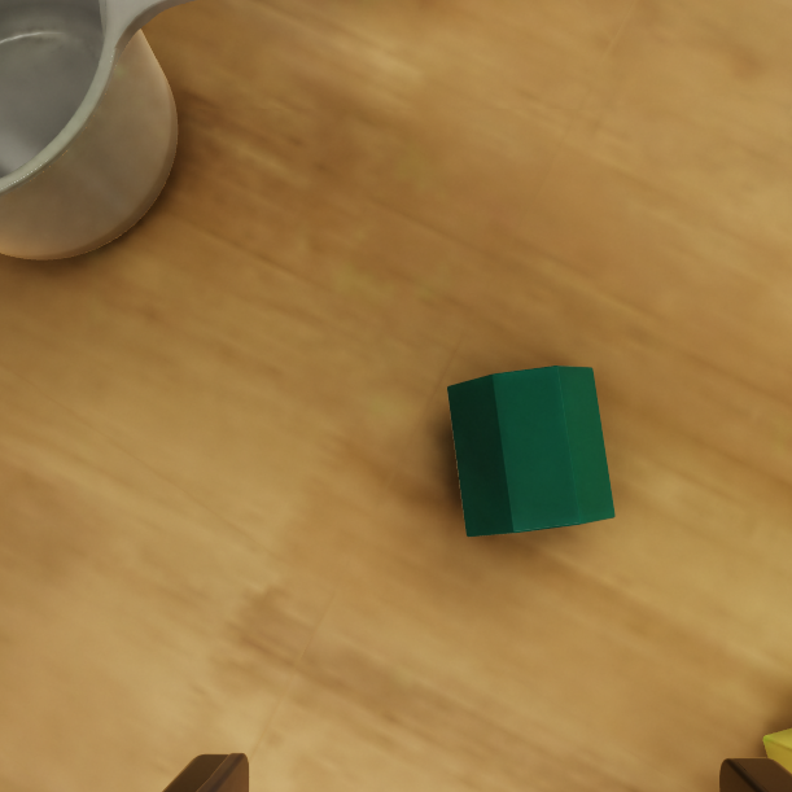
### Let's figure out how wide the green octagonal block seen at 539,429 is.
3.7 centimeters

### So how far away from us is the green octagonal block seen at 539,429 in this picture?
19.7 centimeters

